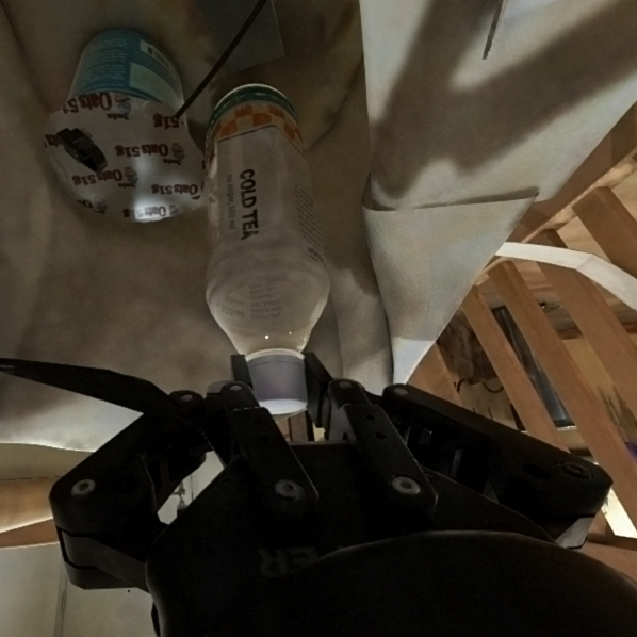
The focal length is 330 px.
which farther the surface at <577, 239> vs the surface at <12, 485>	The surface at <577, 239>.
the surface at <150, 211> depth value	22.8 cm.
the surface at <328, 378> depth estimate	14.2 cm.
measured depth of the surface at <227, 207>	17.4 cm.
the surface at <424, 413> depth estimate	12.2 cm.
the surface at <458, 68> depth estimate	11.5 cm.
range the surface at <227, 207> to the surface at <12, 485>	26.0 cm.
